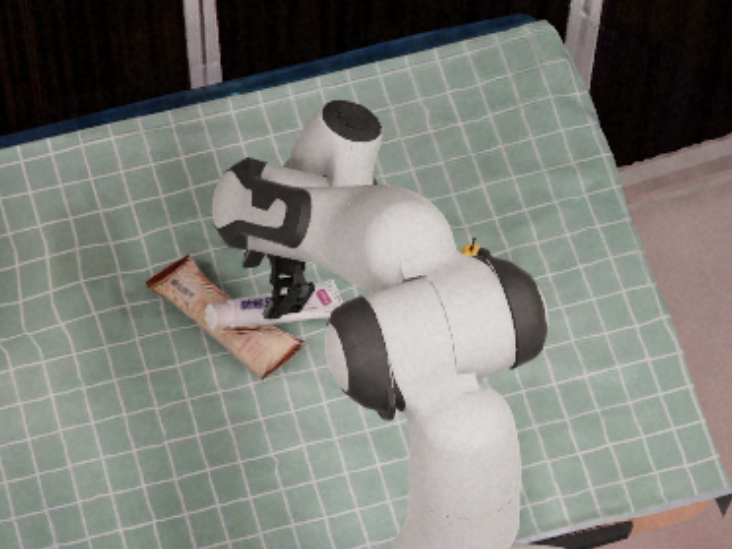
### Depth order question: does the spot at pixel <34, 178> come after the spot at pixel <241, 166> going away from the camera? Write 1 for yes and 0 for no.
1

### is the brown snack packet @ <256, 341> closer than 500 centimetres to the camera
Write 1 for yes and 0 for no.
1

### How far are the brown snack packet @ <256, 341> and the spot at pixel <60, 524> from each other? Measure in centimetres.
32 centimetres

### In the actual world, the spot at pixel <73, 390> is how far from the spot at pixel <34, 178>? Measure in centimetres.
30 centimetres

